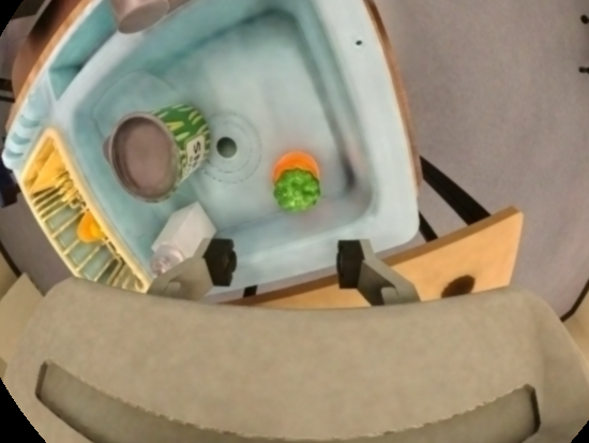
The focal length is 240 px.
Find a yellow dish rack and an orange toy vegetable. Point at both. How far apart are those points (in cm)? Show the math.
Yellow dish rack: at (34, 176), depth ≈ 14.8 cm
Orange toy vegetable: at (292, 190), depth ≈ 15.9 cm
Gap across the image ≈ 30.6 cm
Depth gap = 15.9 - 14.8 = 1.1 cm
Total distance = sqrt(gap across the image^2 + depth gap^2) = sqrt(30.6^2 + 1.1^2) = 30.6 cm
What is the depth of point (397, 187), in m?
0.15
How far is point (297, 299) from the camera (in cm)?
35.1
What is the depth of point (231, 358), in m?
0.05
